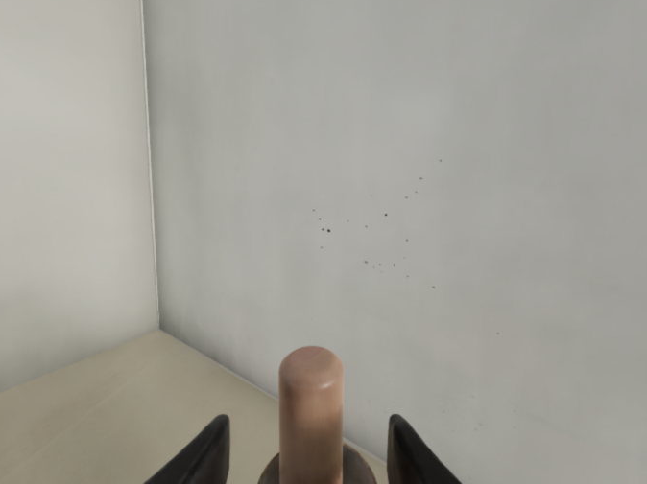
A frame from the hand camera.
The point at 464,254 lies ahead of the gripper tips, along the gripper axis, by 8.7 inches.
Along where the gripper points, the separation between its tips and the point at 551,66 is 6.4 inches.
The lateral correction needed for the point at 551,66 is to the right.
